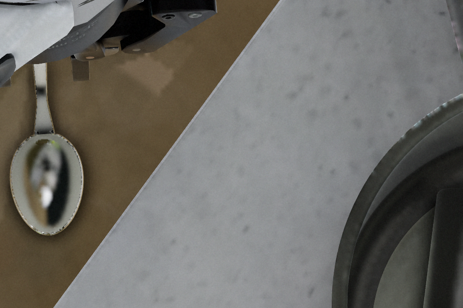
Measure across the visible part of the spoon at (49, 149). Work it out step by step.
Actual span ≈ 2.8 cm
Endpoints: (17, 149), (75, 149)
Span in pixels = 75 − 17 = 58 px
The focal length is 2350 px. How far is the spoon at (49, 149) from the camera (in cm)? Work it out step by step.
Distance = focal length × actual span ÷ span in pixels = 2350 × 2.8 ÷ 58 = 113.4 cm
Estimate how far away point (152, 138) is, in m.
1.118
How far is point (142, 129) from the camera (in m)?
1.119
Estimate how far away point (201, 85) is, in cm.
112.3
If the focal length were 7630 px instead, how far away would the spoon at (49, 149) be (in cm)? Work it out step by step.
Distance = focal length × actual span ÷ span in pixels = 7630 × 2.8 ÷ 58 = 368.3 cm
